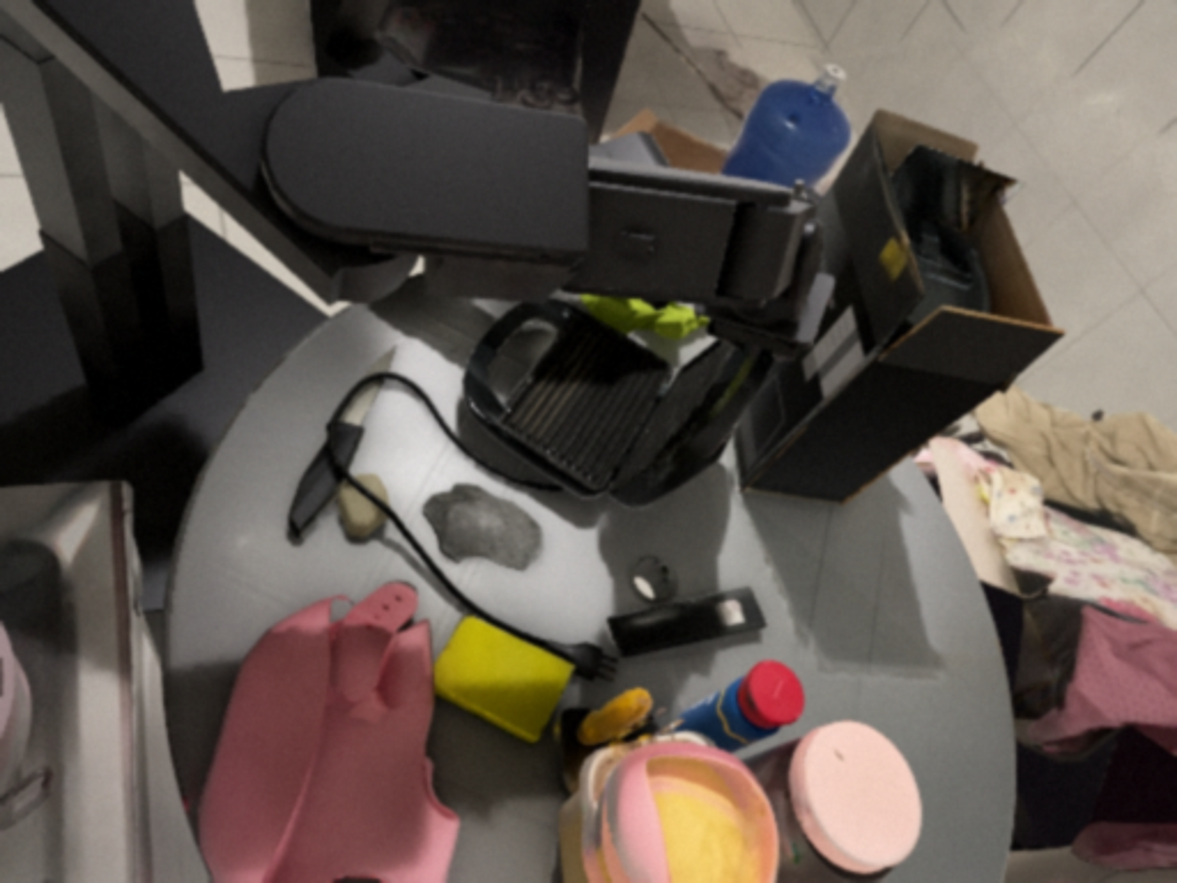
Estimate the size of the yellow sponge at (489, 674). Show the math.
Real size ≈ 11.2 cm
Edge pixels: (443, 650), (553, 707)
Size in pixels = √((553 − 443)² + (707 − 650)²) = 124 px
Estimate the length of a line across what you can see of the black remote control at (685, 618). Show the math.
Real size ≈ 4.7 cm
Edge pixels: (682, 600), (691, 645)
Size in pixels = √((691 − 682)² + (645 − 600)²) = 46 px
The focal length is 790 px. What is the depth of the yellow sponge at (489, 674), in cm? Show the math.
Depth = focal length × real size ÷ size in pixels = 790 × 11.2 ÷ 124 = 71.4 cm
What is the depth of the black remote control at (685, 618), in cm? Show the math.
Depth = focal length × real size ÷ size in pixels = 790 × 4.7 ÷ 46 = 80.7 cm
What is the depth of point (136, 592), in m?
0.664
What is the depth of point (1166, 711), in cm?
89.3
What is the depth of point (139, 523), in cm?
114.3
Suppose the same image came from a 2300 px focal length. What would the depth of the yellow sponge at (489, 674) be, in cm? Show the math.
Depth = focal length × real size ÷ size in pixels = 2300 × 11.2 ÷ 124 = 207.7 cm
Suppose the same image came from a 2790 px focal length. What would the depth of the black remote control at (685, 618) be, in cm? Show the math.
Depth = focal length × real size ÷ size in pixels = 2790 × 4.7 ÷ 46 = 285.1 cm
